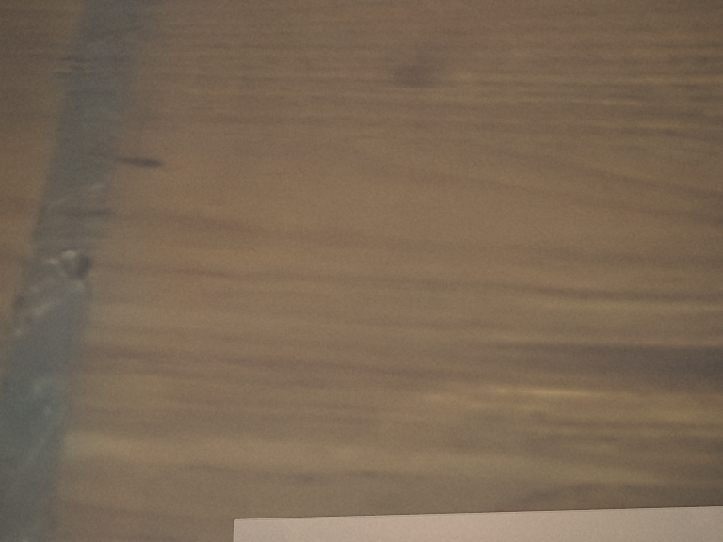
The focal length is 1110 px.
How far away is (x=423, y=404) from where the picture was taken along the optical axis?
0.905ft

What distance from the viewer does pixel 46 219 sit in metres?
0.302

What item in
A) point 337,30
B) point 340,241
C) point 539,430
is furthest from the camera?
point 337,30

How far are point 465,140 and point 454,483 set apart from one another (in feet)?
0.322

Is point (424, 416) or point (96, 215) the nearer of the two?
point (424, 416)

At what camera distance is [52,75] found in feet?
1.061

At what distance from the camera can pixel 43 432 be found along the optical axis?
27.5 centimetres

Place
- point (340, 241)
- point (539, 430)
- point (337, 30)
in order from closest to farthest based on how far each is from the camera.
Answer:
point (539, 430), point (340, 241), point (337, 30)

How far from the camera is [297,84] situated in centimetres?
32.0

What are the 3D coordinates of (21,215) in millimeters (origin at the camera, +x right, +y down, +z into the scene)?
(-93, -15, 303)

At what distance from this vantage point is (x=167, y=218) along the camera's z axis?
0.301 meters

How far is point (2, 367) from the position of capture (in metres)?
0.283

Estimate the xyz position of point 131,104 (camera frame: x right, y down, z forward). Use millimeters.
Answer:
(-66, -48, 318)

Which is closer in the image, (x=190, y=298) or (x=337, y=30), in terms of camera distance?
(x=190, y=298)

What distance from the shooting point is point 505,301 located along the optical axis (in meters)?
0.288

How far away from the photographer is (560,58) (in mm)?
322

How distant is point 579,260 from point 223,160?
10.2 cm

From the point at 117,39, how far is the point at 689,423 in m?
0.195

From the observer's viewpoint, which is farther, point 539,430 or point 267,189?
point 267,189

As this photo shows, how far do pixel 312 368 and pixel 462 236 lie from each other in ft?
0.179

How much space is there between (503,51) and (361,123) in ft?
0.159

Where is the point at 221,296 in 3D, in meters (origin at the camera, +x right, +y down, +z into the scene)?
(-0.037, 0.007, 0.290)

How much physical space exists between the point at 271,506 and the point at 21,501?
6.1cm
